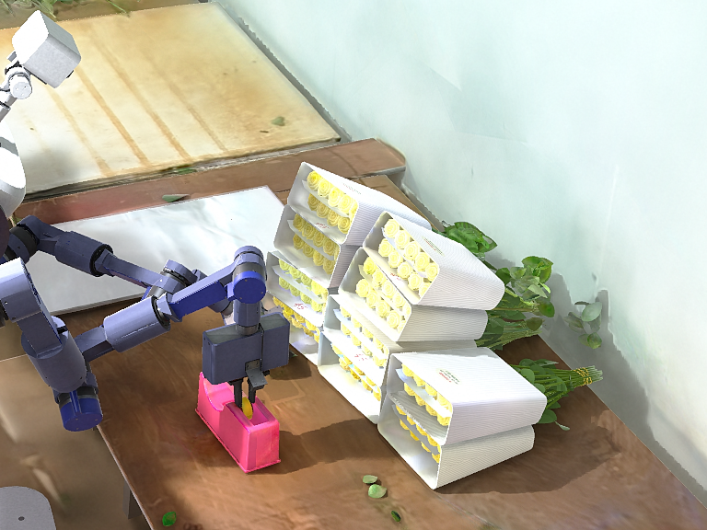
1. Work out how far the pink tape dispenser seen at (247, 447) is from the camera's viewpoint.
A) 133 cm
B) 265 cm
B) 265 cm
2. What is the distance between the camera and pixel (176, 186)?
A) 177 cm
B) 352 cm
B) 352 cm
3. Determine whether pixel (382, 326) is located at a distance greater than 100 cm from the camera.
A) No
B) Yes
B) Yes
